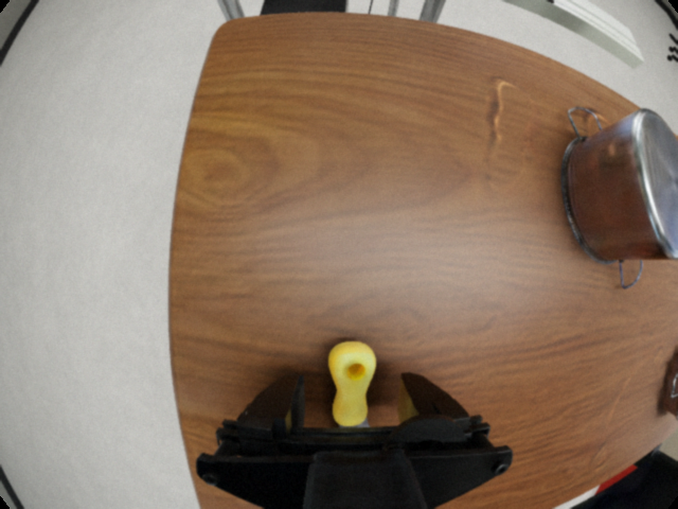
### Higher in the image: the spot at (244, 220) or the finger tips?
the spot at (244, 220)

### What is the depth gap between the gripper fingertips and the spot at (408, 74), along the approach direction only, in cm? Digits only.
1.2

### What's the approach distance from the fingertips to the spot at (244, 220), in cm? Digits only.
1.3

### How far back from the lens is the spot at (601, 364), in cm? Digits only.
14.2

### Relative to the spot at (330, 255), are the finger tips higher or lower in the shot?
lower

